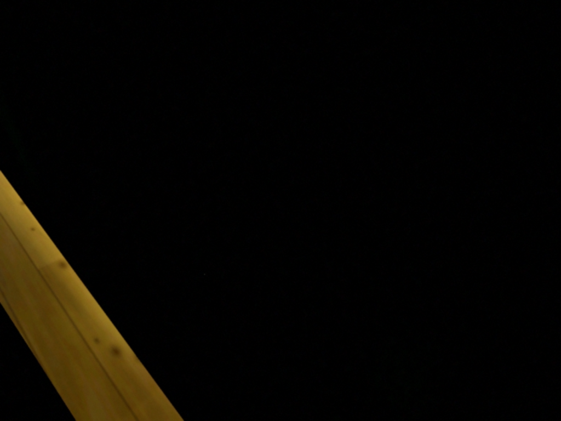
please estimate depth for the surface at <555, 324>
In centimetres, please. 14.3 cm.
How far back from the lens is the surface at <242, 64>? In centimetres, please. 21.2 cm.
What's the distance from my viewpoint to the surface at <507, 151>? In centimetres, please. 13.2 cm.
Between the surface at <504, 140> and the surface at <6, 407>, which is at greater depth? The surface at <6, 407>.
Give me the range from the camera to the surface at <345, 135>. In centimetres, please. 17.9 cm.
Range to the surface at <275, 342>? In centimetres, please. 31.6 cm.
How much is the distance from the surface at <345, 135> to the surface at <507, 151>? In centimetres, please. 6.7 cm.
